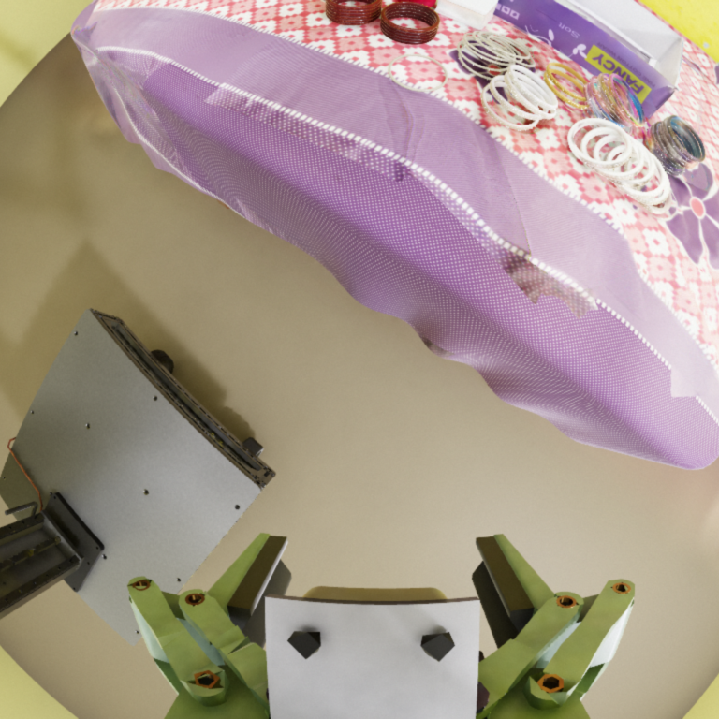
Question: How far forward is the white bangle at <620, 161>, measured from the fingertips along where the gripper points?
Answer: 0.141 m

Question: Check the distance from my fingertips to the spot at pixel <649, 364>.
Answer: 0.310 m

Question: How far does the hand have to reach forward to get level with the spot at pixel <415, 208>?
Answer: 0.148 m

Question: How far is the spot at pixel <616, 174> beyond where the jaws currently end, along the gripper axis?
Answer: 0.149 m

